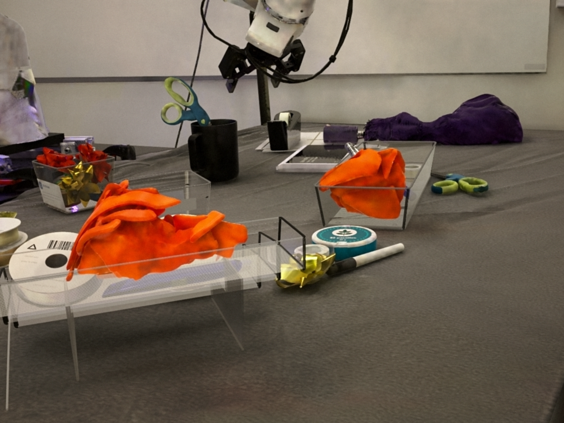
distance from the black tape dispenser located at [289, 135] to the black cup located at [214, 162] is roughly 1ft
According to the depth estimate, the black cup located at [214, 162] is 4ft from the camera.
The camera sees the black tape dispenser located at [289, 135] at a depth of 5ft.
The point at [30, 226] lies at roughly 3ft from the camera.
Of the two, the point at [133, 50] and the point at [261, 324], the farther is the point at [133, 50].
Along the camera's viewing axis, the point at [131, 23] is 7ft out.
